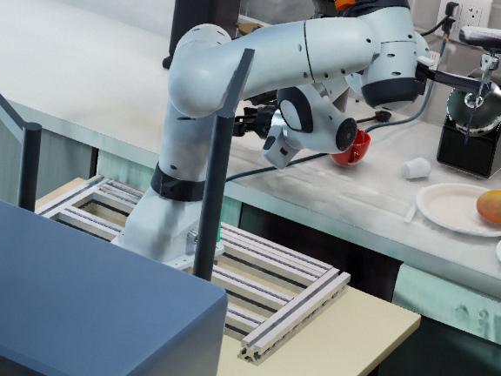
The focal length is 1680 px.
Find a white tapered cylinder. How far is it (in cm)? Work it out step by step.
Location: (408, 169)
Edges: (402, 173), (430, 164)
Apparent size = √((430 − 402)² + (173 − 164)²) = 29 px
True size ≈ 6.3 cm
Distance from the camera = focal length × true size ÷ apparent size = 1680 × 6.3 ÷ 29 = 365.0 cm
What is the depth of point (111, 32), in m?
4.121
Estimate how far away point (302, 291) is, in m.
3.031
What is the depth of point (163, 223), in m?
2.987
